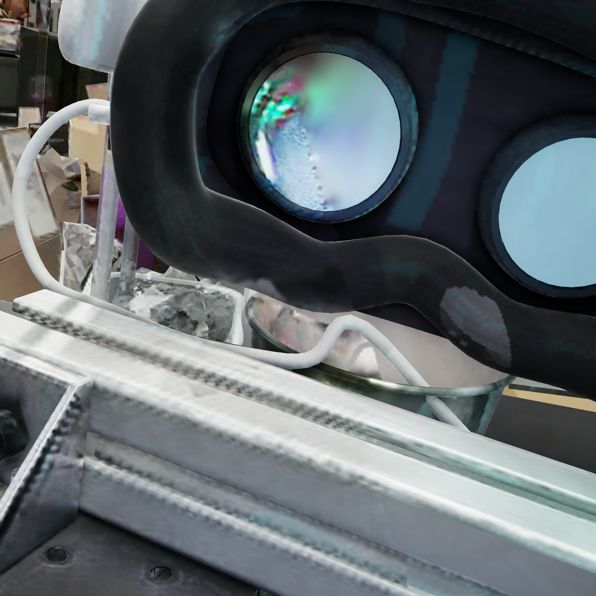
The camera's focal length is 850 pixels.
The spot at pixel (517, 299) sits 11 inches from the camera.
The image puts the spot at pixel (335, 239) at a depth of 11 inches.
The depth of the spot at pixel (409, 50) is 10 inches.
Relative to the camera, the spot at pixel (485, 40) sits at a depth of 10 inches.
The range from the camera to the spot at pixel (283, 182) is 10 inches.
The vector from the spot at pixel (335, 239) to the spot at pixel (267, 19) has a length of 3 inches.
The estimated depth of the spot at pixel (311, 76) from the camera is 10 inches.
